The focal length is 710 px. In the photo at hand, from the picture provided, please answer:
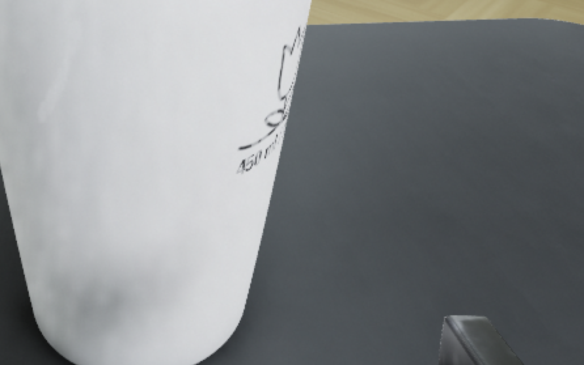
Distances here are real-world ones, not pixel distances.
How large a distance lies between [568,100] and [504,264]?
0.140m

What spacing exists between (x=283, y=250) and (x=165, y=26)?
138mm

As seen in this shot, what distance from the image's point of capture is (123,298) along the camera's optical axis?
0.181 metres

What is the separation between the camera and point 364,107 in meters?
0.342

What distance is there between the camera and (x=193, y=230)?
17.1 centimetres

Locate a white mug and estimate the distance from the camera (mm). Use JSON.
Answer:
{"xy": [121, 250], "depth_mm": 169}

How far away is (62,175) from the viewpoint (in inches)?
6.11

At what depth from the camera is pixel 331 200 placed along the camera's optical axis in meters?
0.283

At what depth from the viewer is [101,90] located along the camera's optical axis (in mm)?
138

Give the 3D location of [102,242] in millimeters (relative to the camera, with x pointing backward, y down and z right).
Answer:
(-167, 14, -46)

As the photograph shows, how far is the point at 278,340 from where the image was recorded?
8.85 inches

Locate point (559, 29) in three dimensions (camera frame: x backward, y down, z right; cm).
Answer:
(-44.2, -9.3, 15.8)

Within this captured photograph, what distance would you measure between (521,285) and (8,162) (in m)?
0.178

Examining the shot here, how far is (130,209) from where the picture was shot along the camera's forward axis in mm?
160

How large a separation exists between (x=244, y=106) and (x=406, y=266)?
0.124m
